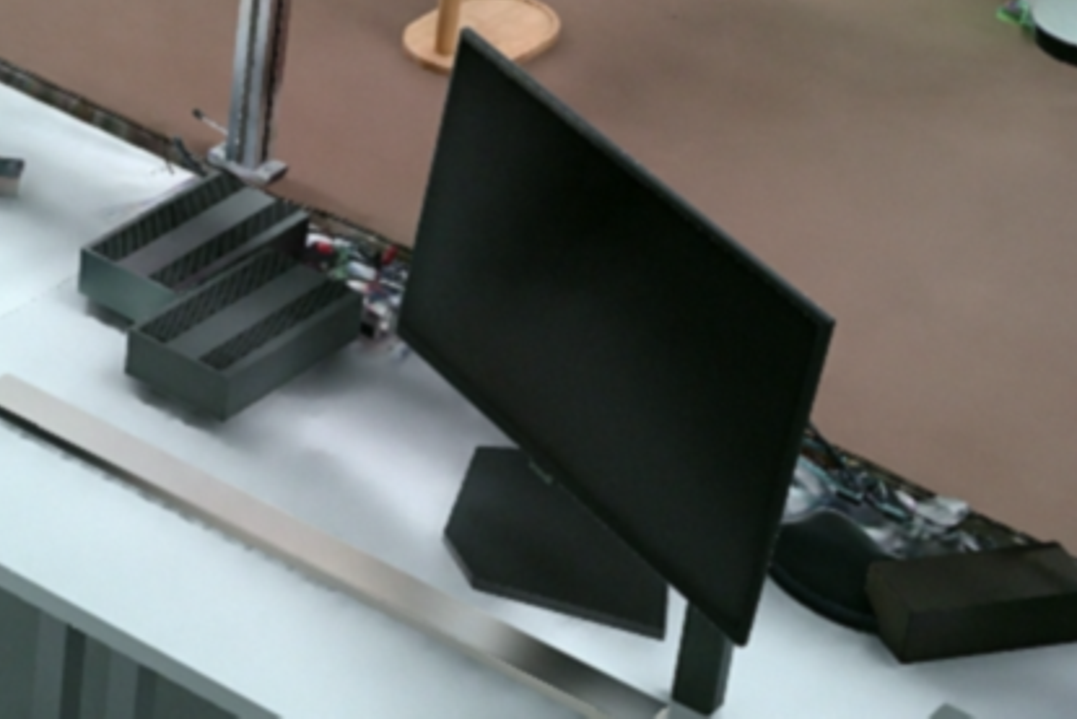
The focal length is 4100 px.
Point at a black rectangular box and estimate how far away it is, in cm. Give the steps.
Position in the image: (932, 587)
Endpoints: (977, 550), (990, 653)
Size in the image = √((990 - 977)² + (653 - 550)²) = 104 px
Physical size ≈ 9.9 cm
Depth = focal length × physical size / size in the image = 4100 × 9.9 / 104 = 390.3 cm
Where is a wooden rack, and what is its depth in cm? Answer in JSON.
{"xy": [491, 11], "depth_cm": 479.7}
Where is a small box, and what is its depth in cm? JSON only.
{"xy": [9, 175], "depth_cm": 434.3}
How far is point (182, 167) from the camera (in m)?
4.465
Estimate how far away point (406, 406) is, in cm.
408.7
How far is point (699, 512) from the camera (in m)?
3.579
